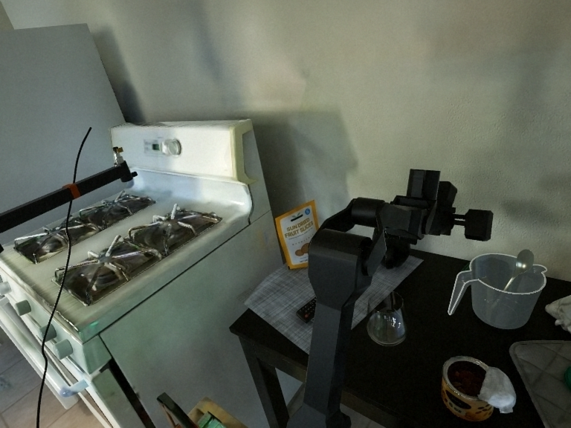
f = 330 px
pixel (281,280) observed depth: 98.7 centimetres
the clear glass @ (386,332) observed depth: 68.5 centimetres
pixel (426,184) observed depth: 63.5 centimetres
